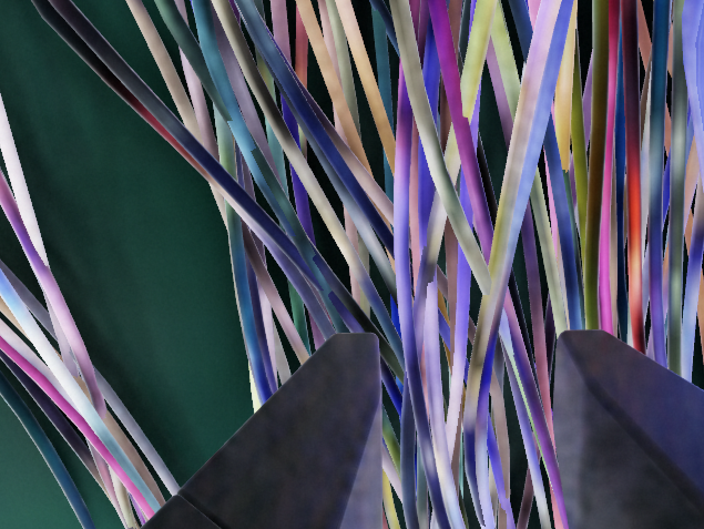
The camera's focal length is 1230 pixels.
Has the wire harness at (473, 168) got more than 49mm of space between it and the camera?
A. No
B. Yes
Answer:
B.
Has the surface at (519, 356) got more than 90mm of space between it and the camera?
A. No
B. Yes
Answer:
B.
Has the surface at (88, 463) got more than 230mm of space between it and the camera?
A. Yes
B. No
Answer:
B.
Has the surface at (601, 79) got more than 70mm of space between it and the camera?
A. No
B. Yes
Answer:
B.
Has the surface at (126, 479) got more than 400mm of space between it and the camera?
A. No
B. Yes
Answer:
A.
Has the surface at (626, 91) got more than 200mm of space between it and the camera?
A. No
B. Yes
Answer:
A.
